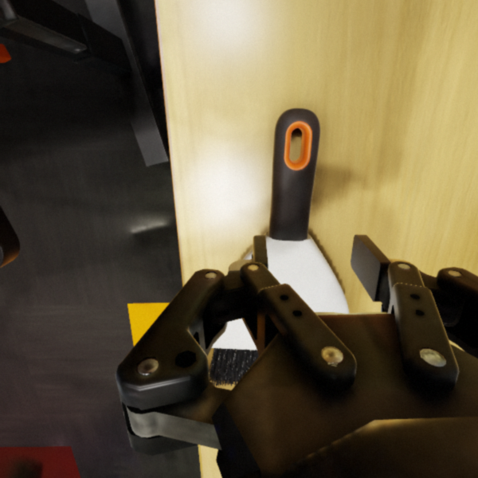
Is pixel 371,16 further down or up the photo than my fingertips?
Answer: up
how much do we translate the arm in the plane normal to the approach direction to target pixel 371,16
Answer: 2.2 inches right; 5.7 inches up
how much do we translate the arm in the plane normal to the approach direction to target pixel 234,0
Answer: 1.8 inches left; 6.1 inches up
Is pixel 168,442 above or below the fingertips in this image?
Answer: below
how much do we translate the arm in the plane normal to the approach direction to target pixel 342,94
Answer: 1.5 inches right; 3.6 inches up
